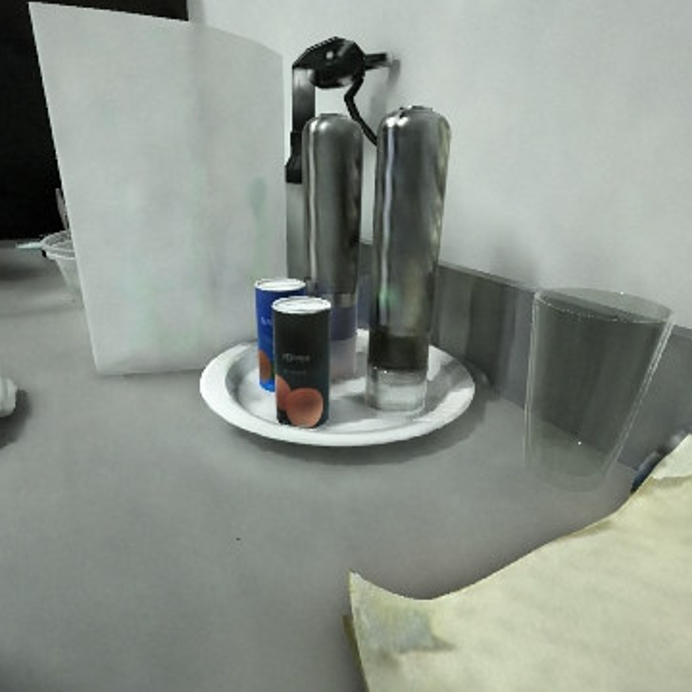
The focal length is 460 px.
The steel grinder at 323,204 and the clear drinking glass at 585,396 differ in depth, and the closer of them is the clear drinking glass.
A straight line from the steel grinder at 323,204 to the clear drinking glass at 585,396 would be 23.6 centimeters long.
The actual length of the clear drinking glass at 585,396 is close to 12.7 centimeters.
